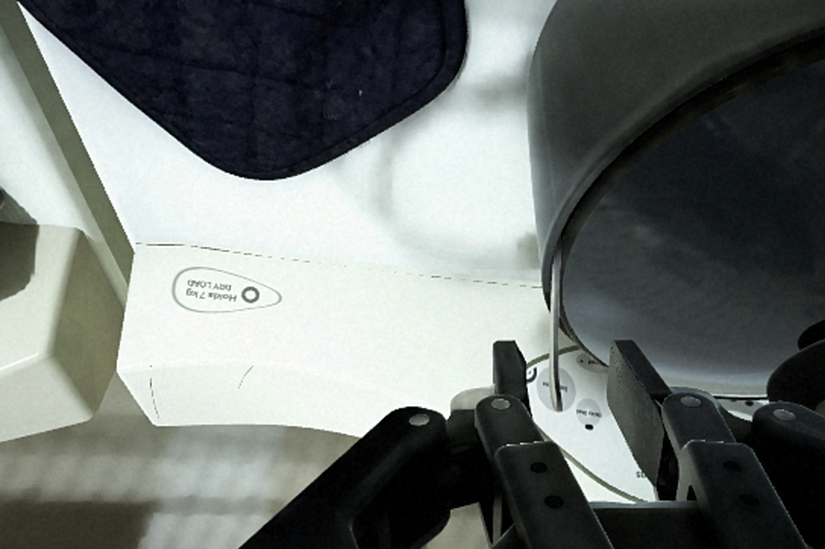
Q: Please estimate how far pixel (596, 156) lies ahead of the gripper tips along its pointing axis. Give it in cm.
A: 1.5 centimeters.
Q: Sideways and up-down adjustment to point the claw at pixel (640, 59)? Give it in cm.
A: Right 2.2 centimeters and up 8.9 centimeters.
Q: My fingers vs pixel (596, 156): how far apart, left to right? Give it in cm.
A: Right 1.0 centimeters.
Q: Along the line the hand is pointing, how far ahead of the fingertips does pixel (640, 59) lie? Give it in cm.
A: 2.2 centimeters.
Q: Seen from my wrist camera, is pixel (596, 156) above or below my line, and how far? Give it in cm.
A: Up 6.2 centimeters.
